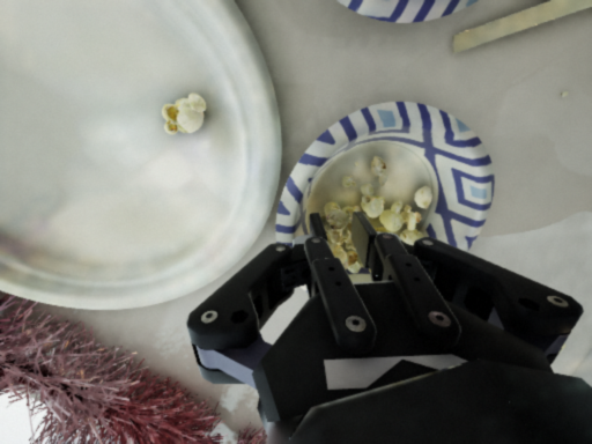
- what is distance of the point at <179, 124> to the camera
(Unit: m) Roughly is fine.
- 0.14 m.
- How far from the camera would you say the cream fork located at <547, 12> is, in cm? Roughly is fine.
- 15 cm.
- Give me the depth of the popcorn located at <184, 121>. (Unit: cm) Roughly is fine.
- 14 cm.
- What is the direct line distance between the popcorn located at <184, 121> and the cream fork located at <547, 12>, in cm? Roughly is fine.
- 23 cm.
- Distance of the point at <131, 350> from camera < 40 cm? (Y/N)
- Y.
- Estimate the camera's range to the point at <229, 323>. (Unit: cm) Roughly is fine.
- 8 cm.
